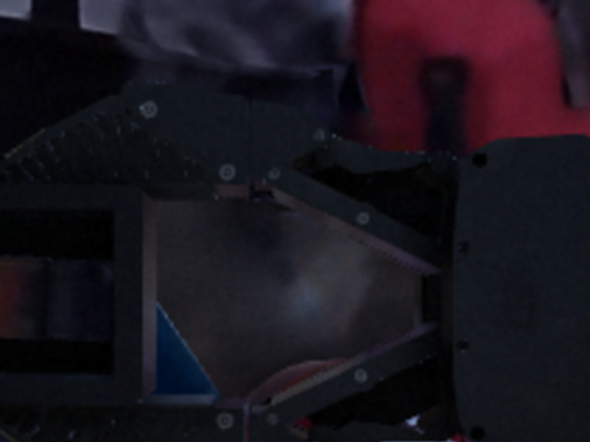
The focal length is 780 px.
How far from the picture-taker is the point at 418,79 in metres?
0.644

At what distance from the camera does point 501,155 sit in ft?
0.673

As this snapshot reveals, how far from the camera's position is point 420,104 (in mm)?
645

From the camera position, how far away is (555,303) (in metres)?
0.201

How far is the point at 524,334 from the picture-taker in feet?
0.656

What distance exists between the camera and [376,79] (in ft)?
2.113

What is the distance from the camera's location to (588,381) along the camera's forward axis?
19.9cm

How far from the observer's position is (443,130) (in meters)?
0.652

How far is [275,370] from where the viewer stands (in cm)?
41.4
